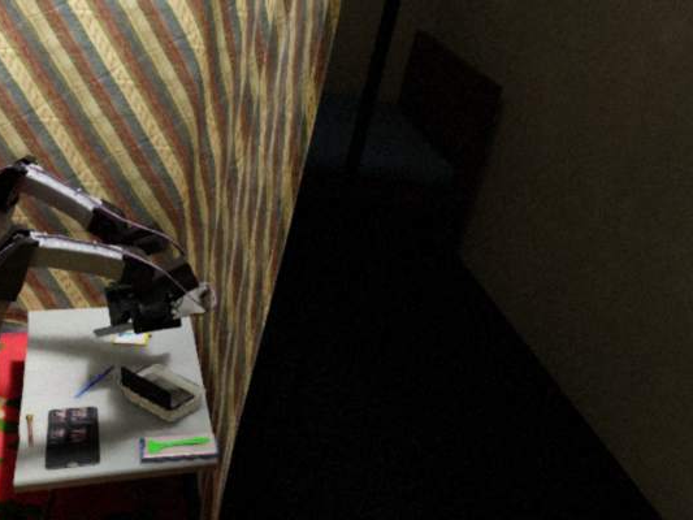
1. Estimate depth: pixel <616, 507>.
It's 2.4 meters away.
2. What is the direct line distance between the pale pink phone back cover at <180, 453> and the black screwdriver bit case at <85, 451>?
~0.2 meters
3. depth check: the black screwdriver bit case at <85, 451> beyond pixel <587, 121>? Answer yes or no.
no
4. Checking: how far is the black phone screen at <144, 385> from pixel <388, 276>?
Somewhere around 1.7 meters.
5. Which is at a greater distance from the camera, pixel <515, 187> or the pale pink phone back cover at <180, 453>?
I'd go with pixel <515, 187>.
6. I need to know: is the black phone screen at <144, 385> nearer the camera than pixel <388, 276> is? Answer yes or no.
yes
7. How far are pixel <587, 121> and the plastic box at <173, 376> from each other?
Around 1.5 meters, point to point.
